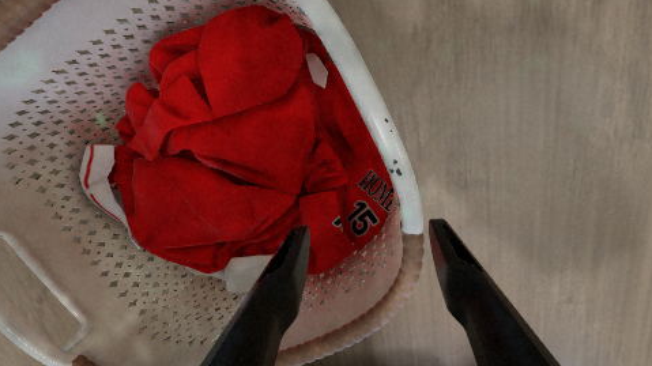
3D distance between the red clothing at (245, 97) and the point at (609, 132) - 29.3 centimeters
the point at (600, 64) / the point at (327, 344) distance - 29.3 centimeters
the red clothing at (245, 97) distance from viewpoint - 21.4 centimeters
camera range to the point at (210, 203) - 24.2 centimeters
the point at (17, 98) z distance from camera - 22.4 centimeters
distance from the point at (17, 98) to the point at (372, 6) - 25.1 centimeters
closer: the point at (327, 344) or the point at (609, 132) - the point at (327, 344)
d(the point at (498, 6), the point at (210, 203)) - 27.0 centimeters
